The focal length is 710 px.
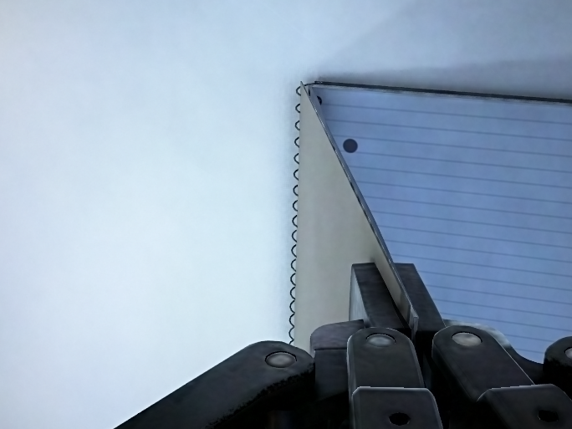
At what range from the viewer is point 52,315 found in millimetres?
417

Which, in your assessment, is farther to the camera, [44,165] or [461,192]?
[44,165]

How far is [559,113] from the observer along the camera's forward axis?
29.8cm

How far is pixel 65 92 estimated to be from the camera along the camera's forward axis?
35.9 cm

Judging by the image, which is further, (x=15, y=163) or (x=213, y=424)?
(x=15, y=163)

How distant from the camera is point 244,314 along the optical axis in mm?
384

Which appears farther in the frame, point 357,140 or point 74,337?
point 74,337

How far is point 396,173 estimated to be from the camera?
1.067ft

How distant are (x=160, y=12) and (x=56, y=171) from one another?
0.11 metres

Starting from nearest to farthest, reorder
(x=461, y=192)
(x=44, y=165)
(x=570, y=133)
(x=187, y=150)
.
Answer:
(x=570, y=133), (x=461, y=192), (x=187, y=150), (x=44, y=165)

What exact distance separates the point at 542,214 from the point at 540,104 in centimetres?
5.0

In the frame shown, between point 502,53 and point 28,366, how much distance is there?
32.8 cm

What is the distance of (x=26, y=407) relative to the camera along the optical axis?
45.1cm

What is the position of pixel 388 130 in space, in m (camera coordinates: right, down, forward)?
(0.046, -0.038, 0.318)

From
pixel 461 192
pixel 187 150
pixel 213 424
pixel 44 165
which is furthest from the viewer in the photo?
pixel 44 165

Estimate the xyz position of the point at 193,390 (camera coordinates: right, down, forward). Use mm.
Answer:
(-14, 27, 111)

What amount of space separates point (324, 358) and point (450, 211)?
0.21 metres

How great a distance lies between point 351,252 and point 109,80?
0.20 m

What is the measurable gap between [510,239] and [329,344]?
0.692ft

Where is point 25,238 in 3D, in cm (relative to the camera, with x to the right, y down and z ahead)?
(-14.7, 1.4, 40.0)

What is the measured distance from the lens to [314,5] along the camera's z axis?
312 mm

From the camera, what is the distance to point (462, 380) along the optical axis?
11.4 centimetres

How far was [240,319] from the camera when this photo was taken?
386 millimetres
